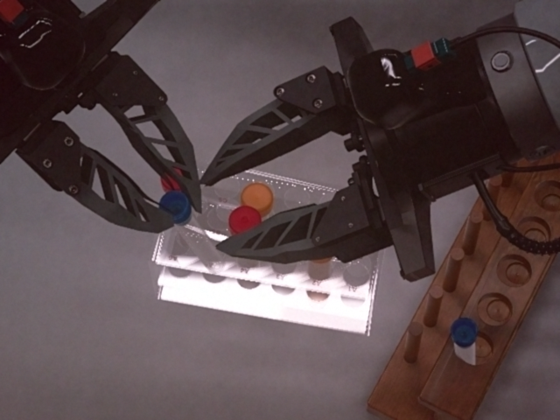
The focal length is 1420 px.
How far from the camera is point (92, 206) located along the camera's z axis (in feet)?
2.396

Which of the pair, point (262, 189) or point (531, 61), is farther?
point (262, 189)

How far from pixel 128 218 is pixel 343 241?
0.113 m

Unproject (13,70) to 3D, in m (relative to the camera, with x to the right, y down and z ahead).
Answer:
(-0.125, -0.065, 0.664)

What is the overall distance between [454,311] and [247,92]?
0.232 meters

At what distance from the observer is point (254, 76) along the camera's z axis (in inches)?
42.21

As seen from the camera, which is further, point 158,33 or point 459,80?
point 158,33

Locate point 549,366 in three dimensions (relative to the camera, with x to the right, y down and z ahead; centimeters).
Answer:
(18.6, 10.7, 97.8)

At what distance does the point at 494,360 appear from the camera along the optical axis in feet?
2.919

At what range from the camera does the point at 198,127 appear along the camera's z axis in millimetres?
1054

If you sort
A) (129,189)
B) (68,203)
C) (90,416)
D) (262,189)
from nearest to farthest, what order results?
(129,189) < (262,189) < (90,416) < (68,203)

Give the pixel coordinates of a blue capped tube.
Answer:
(196, 241)

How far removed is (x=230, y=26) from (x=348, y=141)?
0.357m

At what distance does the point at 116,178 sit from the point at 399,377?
1.006 ft

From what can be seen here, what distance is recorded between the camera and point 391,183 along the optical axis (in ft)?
2.366

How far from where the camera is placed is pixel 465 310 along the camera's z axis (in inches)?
35.60

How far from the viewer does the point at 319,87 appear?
75.6 centimetres

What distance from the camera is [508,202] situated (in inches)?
39.78
